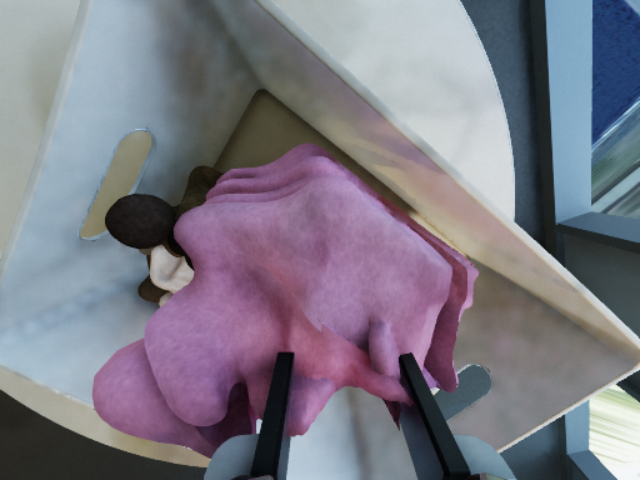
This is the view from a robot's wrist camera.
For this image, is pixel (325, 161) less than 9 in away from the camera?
Yes
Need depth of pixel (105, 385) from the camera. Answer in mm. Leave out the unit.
80
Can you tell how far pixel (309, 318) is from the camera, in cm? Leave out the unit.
8.6
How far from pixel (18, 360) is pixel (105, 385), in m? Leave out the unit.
0.169
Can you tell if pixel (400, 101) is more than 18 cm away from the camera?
Yes
